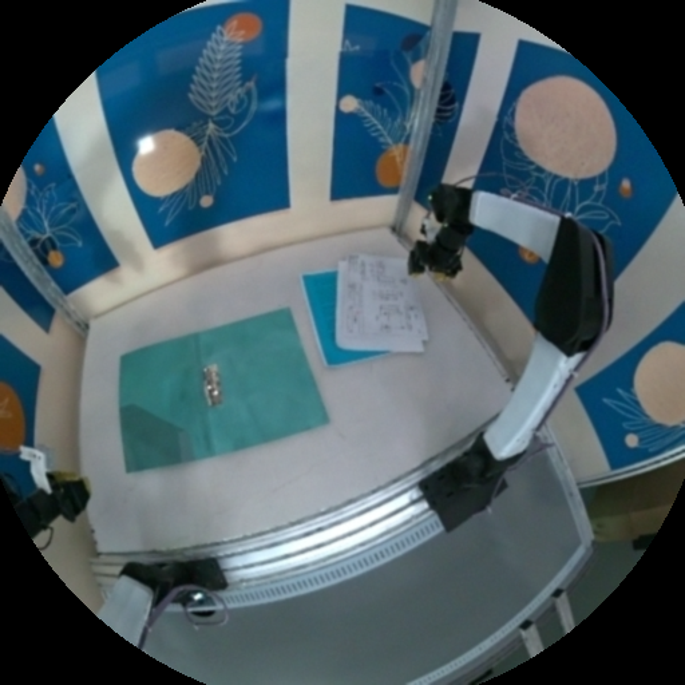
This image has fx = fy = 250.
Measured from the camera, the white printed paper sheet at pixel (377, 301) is 26 inches away.
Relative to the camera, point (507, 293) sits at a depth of 22 inches.
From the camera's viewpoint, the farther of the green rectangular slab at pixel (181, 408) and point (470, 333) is point (470, 333).
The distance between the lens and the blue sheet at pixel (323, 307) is 25 inches.
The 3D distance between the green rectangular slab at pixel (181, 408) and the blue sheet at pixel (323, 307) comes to 16 inches.
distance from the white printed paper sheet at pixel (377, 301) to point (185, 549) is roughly 29 inches
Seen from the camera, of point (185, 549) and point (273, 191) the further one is point (273, 191).
